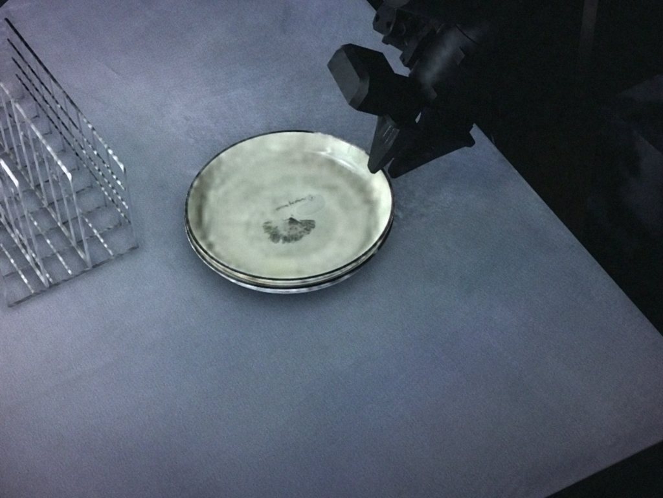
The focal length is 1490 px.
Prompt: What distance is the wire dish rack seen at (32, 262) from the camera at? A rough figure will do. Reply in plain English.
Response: The wire dish rack seen at (32, 262) is at a depth of 4 feet.

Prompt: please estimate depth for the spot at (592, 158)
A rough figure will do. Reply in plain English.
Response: In this image, the depth of the spot at (592, 158) is roughly 7 feet.

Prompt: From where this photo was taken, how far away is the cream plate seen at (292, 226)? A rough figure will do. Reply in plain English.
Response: The camera is separated from the cream plate seen at (292, 226) by 4 feet.

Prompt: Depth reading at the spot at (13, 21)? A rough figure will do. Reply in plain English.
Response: The spot at (13, 21) is at a depth of 5 feet.

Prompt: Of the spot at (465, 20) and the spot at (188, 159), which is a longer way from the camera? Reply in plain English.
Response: Of the spot at (465, 20) and the spot at (188, 159), the camera is farther from the spot at (188, 159).

